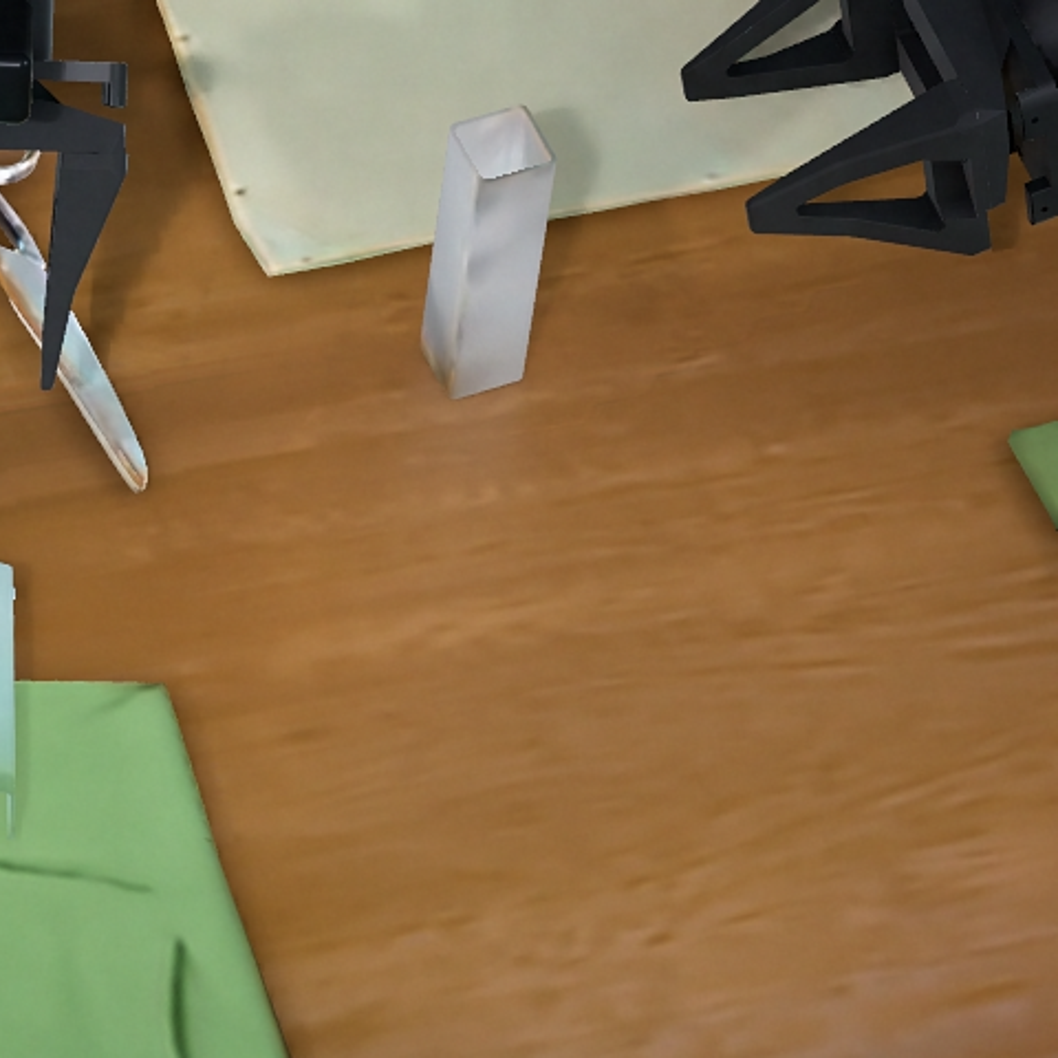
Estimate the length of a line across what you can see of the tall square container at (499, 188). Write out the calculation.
Real span ≈ 3.6 cm
Edge pixels: (434, 244), (542, 259)
Span in the image = √((542 − 434)² + (259 − 244)²) = 109 px
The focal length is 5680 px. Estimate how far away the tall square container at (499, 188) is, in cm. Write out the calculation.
Distance = focal length × real span ÷ span in the image = 5680 × 3.6 ÷ 109 = 187.6 cm
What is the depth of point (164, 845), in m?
1.736
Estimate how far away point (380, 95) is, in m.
1.951
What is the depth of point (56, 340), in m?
1.745
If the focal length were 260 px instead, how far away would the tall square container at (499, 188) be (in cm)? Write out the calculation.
Distance = focal length × real span ÷ span in the image = 260 × 3.6 ÷ 109 = 8.6 cm
